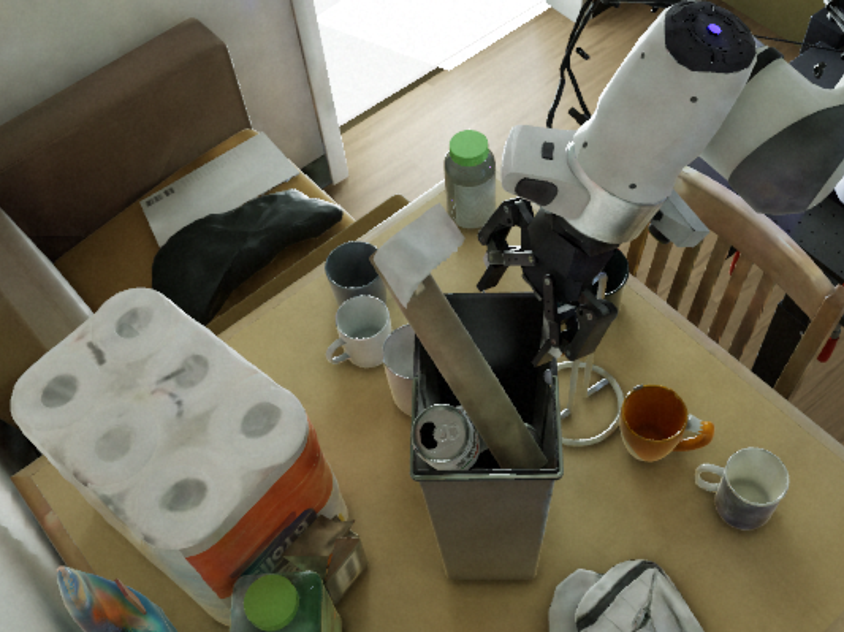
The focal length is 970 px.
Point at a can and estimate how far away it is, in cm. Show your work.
Location: (439, 434)
Edge pixels: (445, 404), (445, 470)
Apparent span = 470 - 404 = 66 px
Real span ≈ 6.2 cm
Distance = focal length × real span / apparent span = 970 × 6.2 / 66 = 91.1 cm
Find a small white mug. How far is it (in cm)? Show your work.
Location: (357, 314)
Edge pixels: (353, 363), (370, 296)
Apparent span = √((370 - 353)² + (363 - 296)²) = 69 px
Real span ≈ 10.2 cm
Distance = focal length × real span / apparent span = 970 × 10.2 / 69 = 143.4 cm
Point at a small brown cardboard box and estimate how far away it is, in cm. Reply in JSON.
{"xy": [322, 552], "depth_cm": 114.5}
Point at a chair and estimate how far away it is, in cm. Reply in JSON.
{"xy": [789, 273], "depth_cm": 139.0}
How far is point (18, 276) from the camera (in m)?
1.548
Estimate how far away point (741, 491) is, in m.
1.287
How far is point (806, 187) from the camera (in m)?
0.729
